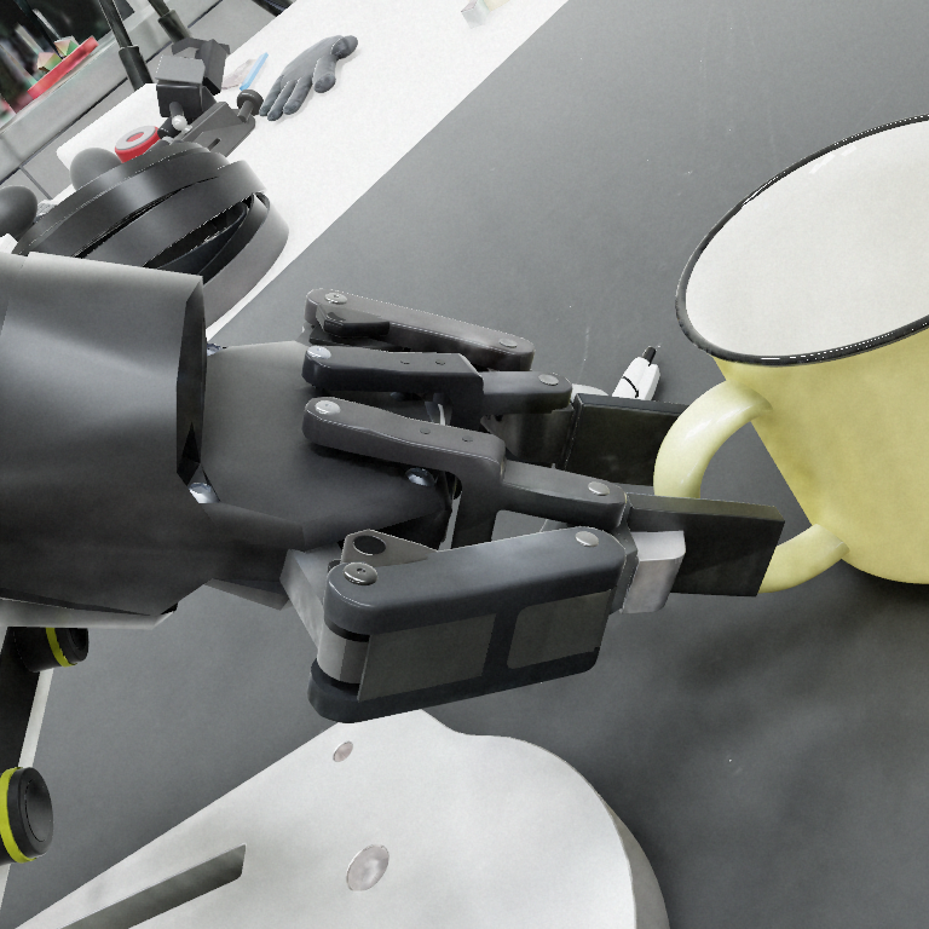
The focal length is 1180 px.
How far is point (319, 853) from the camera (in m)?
0.316
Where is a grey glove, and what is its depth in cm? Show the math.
Position in the image: (282, 92)
Endpoints: (261, 116), (356, 37)
Apparent size = sqrt((356 - 261)^2 + (116 - 37)^2) = 124 px
Real size ≈ 12.8 cm
Distance from the camera = focal length * real size / apparent size = 1180 * 12.8 / 124 = 121.8 cm
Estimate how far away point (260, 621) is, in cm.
45.5
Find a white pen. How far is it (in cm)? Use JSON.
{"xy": [646, 373], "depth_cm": 43.5}
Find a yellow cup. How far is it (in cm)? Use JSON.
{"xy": [917, 448], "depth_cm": 26.7}
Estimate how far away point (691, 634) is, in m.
0.337
